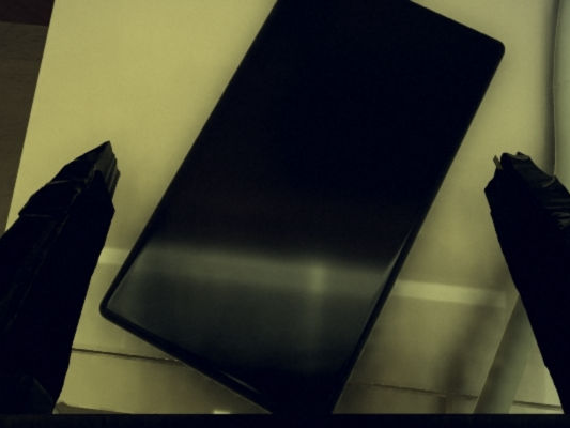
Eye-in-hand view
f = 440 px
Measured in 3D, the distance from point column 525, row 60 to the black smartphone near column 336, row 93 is 0.068 metres.
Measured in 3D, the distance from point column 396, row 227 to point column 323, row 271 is 0.026 metres.
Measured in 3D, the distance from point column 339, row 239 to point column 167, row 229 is 0.052 metres.
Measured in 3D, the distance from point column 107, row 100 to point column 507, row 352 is 0.144 metres.
